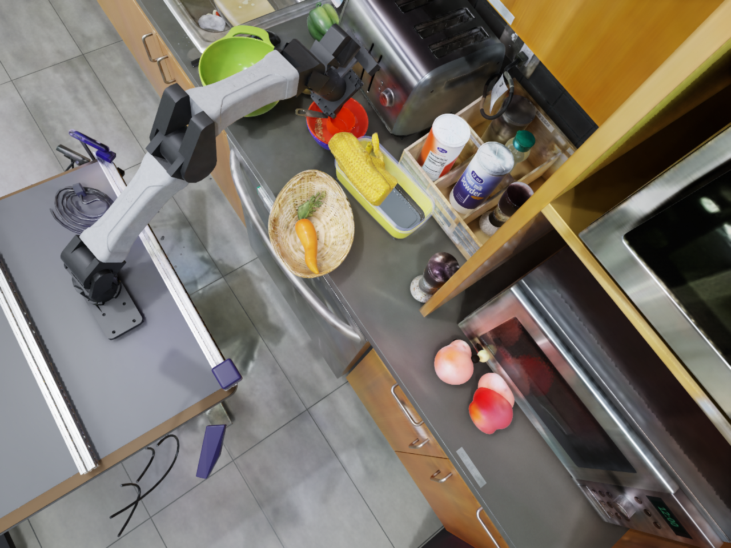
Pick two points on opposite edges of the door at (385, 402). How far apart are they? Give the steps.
Actual size: about 29.7 cm
Opposite edges: (358, 363), (420, 454)
Apparent size = sqrt((420 - 358)^2 + (454 - 363)^2) = 110 px
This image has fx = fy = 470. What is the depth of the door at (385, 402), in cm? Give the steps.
Depth = focal length * actual size / apparent size = 470 * 29.7 / 110 = 126.9 cm
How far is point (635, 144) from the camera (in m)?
0.534
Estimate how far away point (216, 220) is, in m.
1.908
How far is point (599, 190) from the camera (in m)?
0.527
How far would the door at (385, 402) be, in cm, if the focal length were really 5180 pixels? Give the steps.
Depth = focal length * actual size / apparent size = 5180 * 29.7 / 110 = 1398.6 cm
